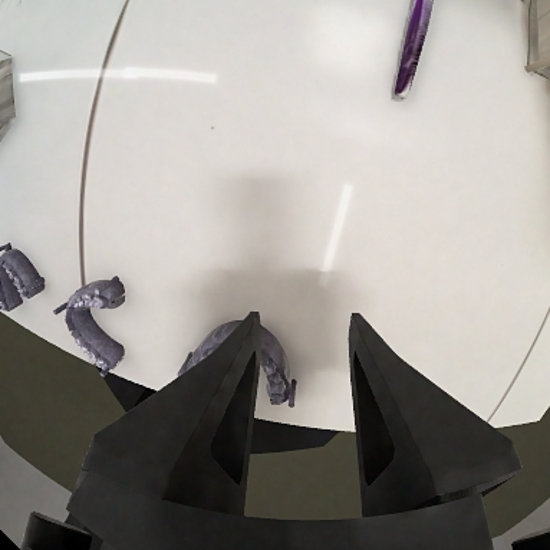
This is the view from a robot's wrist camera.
Up/down (gripper camera) from the tool axis to the clear container at pixel (x=9, y=124) - Up.
Vertical direction from the gripper's centerline to the toothbrush in wrist view - Up.
left/right shift for the toothbrush - Right by 65 mm.
the clear container at pixel (x=9, y=124) left or right of hand - Left.
the gray dental mold at pixel (x=28, y=282) L/R of the gripper - Left.
the surface at (x=6, y=131) distance (gripper tips) - 321 mm.
